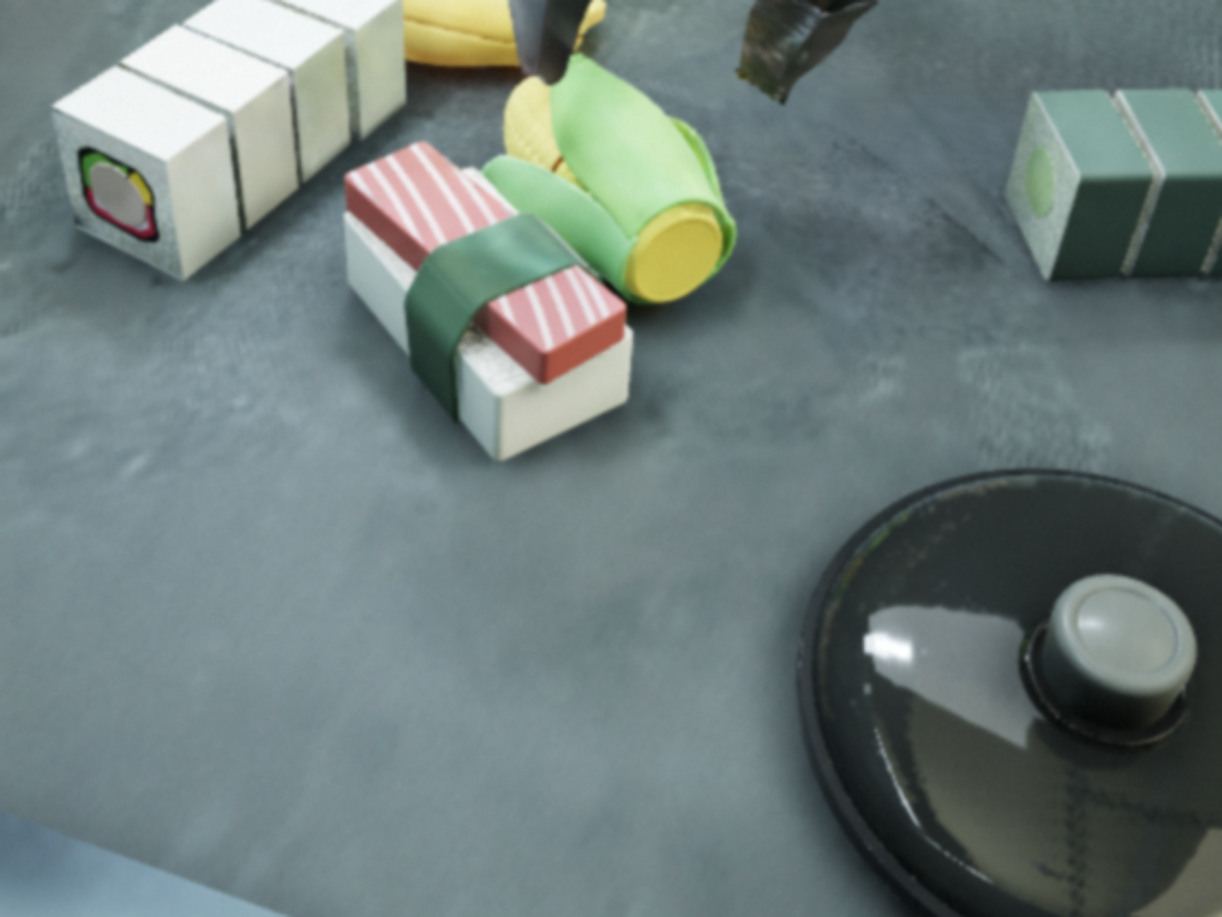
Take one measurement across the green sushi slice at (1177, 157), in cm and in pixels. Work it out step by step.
Physical size ≈ 4.9 cm
Edges: (1173, 89), (1185, 277)
Apparent size = √((1185 - 1173)² + (277 - 89)²) = 188 px
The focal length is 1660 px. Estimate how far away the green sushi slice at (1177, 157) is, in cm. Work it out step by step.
Depth = focal length · physical size / apparent size = 1660 · 4.9 / 188 = 43.3 cm
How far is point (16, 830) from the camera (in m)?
0.26
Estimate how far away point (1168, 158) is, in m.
0.41
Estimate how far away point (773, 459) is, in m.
0.38
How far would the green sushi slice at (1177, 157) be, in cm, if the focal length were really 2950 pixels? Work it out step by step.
Depth = focal length · physical size / apparent size = 2950 · 4.9 / 188 = 76.9 cm
